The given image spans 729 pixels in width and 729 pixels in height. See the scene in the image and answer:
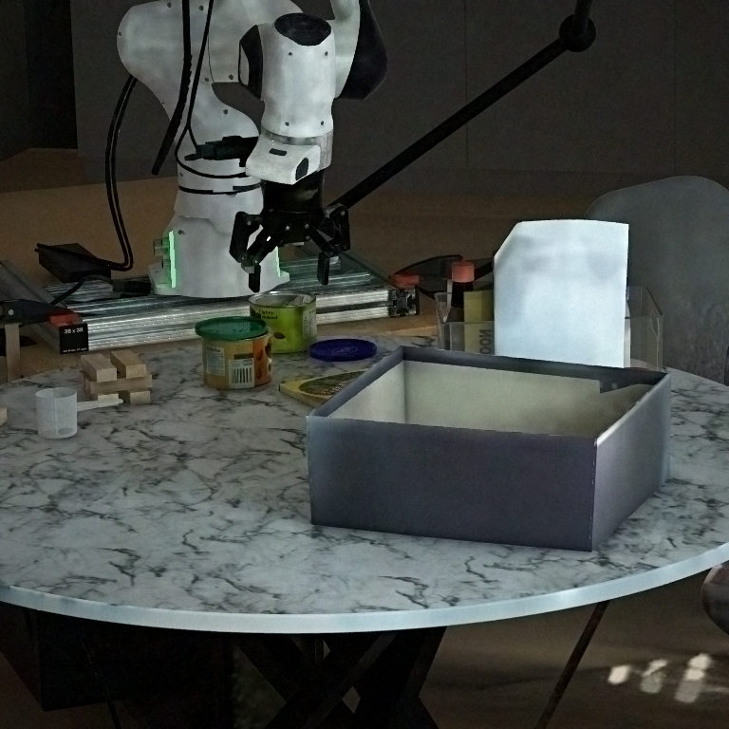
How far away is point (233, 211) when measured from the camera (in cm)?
370.6

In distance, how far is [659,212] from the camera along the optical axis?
4.122 meters

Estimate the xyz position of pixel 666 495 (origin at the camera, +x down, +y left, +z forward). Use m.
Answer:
(0.137, -0.314, 2.917)

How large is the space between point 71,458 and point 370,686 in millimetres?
419

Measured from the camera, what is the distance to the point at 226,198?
3701 mm

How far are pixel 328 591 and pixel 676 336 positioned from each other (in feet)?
5.294

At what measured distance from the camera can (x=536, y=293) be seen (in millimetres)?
3119

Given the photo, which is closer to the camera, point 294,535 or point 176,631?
point 294,535

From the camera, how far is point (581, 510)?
2738mm

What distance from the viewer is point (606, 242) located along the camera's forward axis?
3110 mm

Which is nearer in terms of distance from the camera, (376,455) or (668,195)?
(376,455)

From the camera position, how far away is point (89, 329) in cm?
364.9

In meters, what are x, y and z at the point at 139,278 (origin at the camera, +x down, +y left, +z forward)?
(-0.119, 0.313, 3.895)

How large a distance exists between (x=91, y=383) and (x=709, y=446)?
2.402ft

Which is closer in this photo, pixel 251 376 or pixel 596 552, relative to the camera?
pixel 596 552

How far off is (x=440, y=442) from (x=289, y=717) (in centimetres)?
48.7

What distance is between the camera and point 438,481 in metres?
2.781

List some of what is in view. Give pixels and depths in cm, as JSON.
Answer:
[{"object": "blue lid", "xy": [345, 346], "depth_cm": 352.5}, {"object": "tin", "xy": [224, 357], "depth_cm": 334.6}, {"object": "dark grey box", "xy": [459, 433], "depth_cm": 275.7}, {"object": "cloudy plastic scoop", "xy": [51, 409], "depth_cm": 316.2}]
